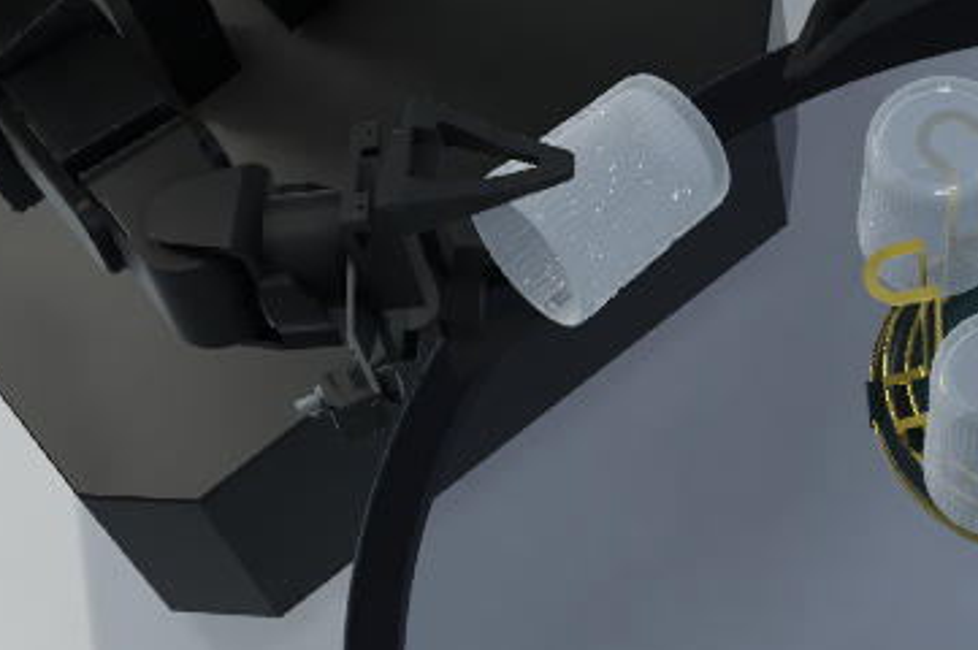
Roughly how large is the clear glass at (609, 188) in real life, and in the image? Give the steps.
Real span ~ 11.9 cm
Endpoints: (507, 278), (698, 111)
Span in the image = sqrt((698 - 507)**2 + (278 - 111)**2) = 254 px
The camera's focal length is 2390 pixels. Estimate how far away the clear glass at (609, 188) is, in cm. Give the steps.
Depth = focal length * real span / span in the image = 2390 * 11.9 / 254 = 112.0 cm
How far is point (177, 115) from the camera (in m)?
1.176
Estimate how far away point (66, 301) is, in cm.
168.4
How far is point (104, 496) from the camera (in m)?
1.616
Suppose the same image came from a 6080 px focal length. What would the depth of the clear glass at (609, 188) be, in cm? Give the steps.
Depth = focal length * real span / span in the image = 6080 * 11.9 / 254 = 284.9 cm
